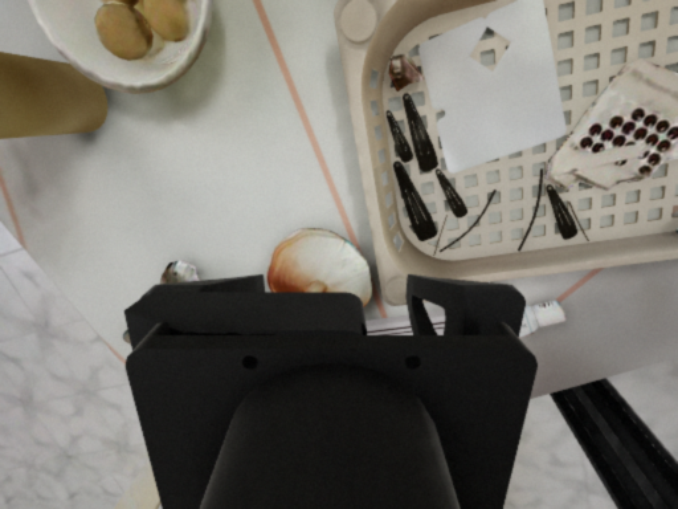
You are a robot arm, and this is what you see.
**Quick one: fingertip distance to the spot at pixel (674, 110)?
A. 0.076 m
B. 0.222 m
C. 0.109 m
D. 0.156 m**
B. 0.222 m

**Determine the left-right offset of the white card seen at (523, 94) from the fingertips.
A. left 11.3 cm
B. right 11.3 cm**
B. right 11.3 cm

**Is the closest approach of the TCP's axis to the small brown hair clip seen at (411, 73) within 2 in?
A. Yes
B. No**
B. No

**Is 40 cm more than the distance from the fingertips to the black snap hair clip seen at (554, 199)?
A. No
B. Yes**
B. Yes

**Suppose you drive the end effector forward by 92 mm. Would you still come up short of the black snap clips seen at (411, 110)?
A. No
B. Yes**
A. No

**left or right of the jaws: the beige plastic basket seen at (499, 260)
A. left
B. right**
B. right

